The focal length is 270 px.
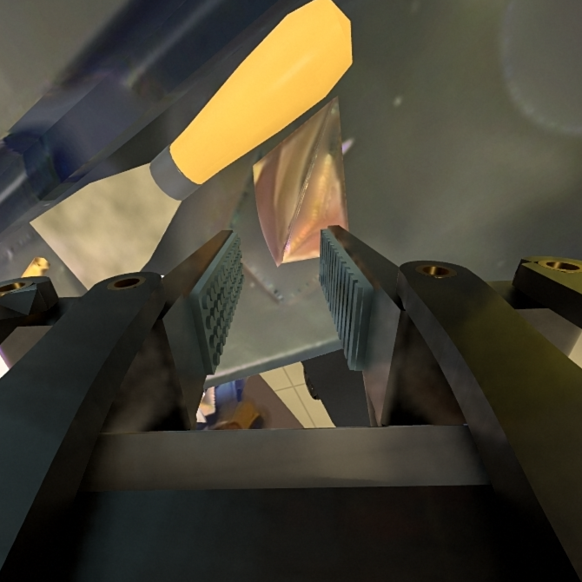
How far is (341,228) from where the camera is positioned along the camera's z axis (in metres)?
0.104

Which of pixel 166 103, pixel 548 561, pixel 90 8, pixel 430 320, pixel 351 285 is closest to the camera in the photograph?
pixel 548 561

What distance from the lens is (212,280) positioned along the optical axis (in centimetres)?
6.7

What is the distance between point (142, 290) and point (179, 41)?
11.8cm

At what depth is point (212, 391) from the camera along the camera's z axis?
980 millimetres

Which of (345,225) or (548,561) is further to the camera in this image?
(345,225)

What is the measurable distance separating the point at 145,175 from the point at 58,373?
0.131m

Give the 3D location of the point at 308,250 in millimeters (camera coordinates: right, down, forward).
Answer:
(8, -20, 139)

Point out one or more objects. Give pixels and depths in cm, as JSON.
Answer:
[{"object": "metal scraper", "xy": [279, 85], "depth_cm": 9.5}]

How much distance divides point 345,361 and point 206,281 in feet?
2.300

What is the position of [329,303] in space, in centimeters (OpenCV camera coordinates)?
(1.3, 0.5, 9.3)

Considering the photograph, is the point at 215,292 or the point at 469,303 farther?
the point at 215,292

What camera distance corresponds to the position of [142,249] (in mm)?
146

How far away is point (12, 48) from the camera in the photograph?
0.102m

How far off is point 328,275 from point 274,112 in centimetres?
6.3

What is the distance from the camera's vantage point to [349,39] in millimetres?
94

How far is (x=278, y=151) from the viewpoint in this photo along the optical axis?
0.383 feet

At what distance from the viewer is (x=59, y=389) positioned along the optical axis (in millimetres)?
22
